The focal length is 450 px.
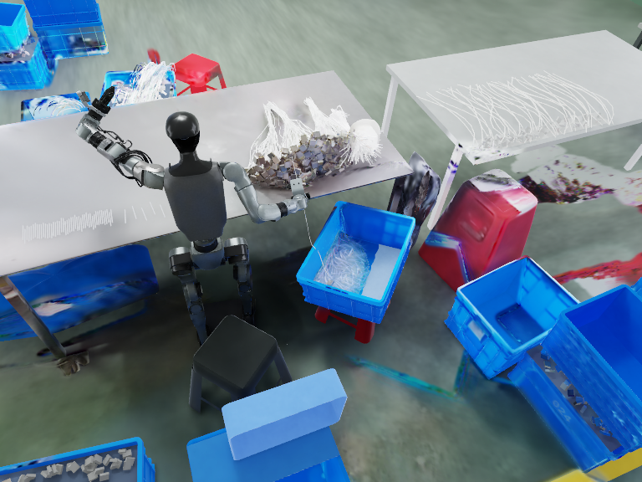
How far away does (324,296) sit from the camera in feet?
6.875

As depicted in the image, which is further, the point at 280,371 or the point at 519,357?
the point at 519,357

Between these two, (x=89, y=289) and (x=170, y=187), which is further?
(x=89, y=289)

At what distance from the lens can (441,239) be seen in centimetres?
264.8

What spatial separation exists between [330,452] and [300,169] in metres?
1.174

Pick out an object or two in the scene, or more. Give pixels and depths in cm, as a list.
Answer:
- plastic seat (235, 346): 190.4 cm
- blue plastic crate (364, 223): 237.3 cm

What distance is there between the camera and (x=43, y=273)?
7.155 feet

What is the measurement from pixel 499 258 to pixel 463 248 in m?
0.200

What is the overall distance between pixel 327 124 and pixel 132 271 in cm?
124.3

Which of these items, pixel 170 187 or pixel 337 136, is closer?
pixel 170 187

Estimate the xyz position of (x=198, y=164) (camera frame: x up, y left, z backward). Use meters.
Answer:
(0.270, 0.433, -1.596)

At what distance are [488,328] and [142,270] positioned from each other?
5.810 ft

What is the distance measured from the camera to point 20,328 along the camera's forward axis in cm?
209.1

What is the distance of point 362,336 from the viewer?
94.62 inches

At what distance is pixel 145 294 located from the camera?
2.279 m

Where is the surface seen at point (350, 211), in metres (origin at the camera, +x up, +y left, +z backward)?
(0.155, -0.155, -2.357)

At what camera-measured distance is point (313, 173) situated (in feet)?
7.025

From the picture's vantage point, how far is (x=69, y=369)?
87.03 inches
